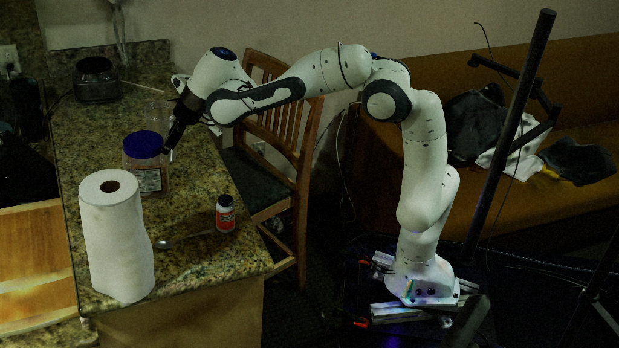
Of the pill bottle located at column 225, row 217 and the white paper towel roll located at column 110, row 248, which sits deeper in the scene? pill bottle
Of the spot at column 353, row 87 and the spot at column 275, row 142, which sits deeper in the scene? spot at column 275, row 142
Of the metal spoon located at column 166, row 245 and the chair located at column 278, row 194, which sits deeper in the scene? chair
